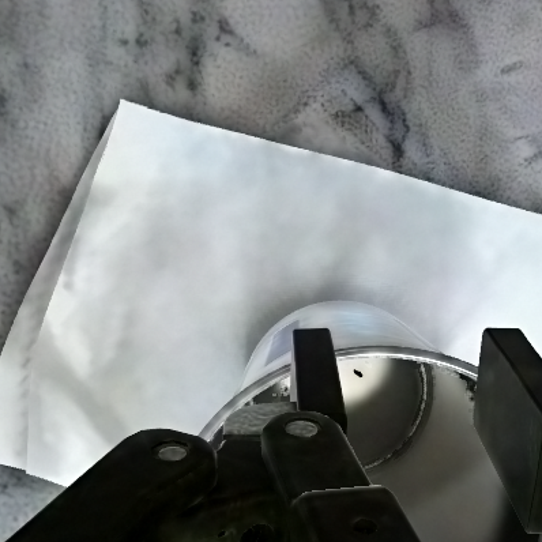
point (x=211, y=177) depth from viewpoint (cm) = 30
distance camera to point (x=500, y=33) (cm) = 30
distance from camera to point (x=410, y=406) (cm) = 31
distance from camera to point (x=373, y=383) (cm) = 31
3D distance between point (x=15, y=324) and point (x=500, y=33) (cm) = 19
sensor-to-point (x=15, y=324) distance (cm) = 31
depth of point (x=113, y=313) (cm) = 30
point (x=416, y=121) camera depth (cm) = 30
